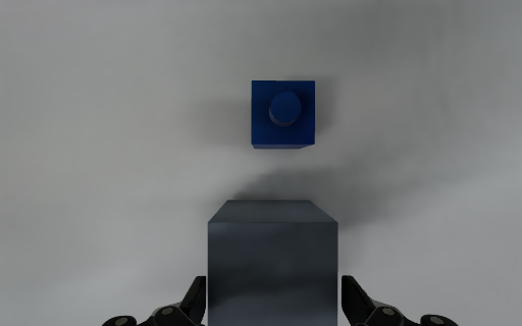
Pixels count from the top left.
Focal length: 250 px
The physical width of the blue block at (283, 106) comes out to 0.045 metres.
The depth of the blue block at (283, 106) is 0.156 metres.
